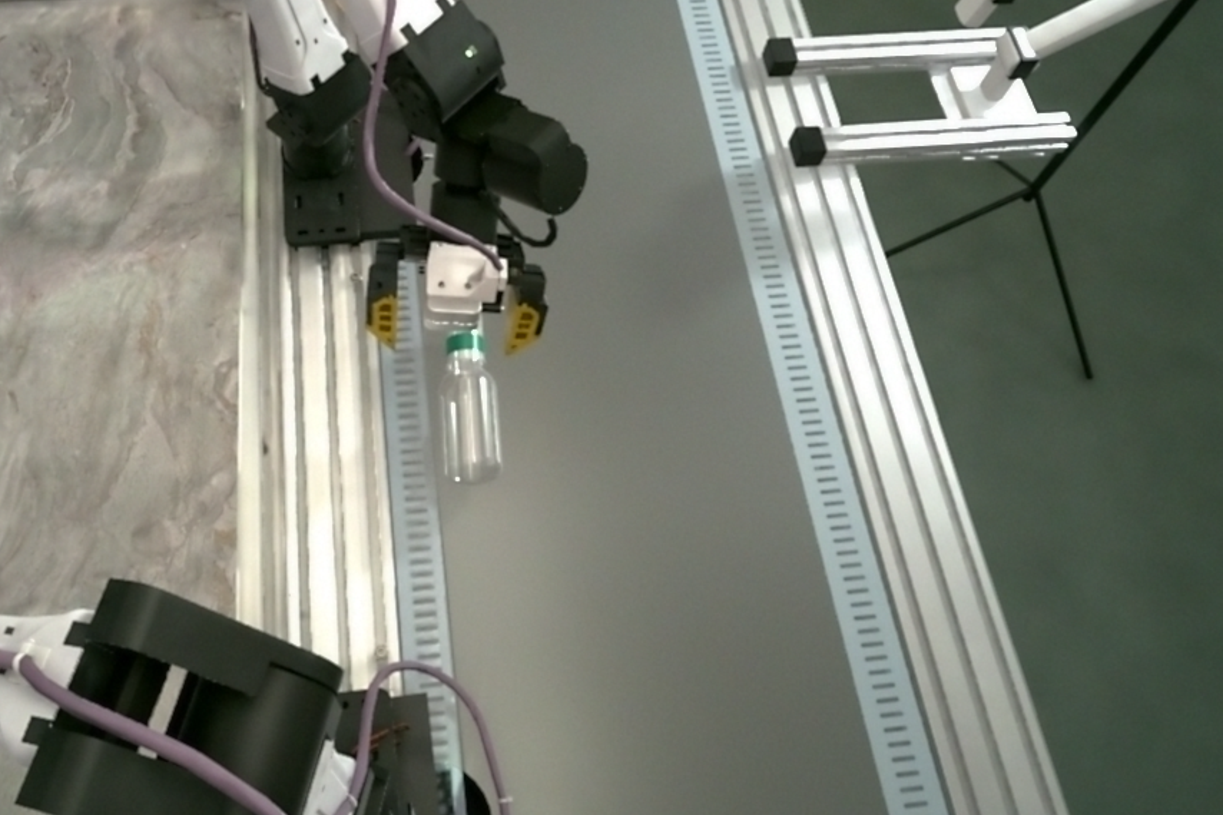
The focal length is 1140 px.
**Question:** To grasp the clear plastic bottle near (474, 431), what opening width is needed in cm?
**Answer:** 5 centimeters.

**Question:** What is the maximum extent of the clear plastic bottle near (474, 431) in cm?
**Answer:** 11 centimeters.

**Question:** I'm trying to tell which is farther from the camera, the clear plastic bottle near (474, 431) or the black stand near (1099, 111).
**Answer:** The black stand.

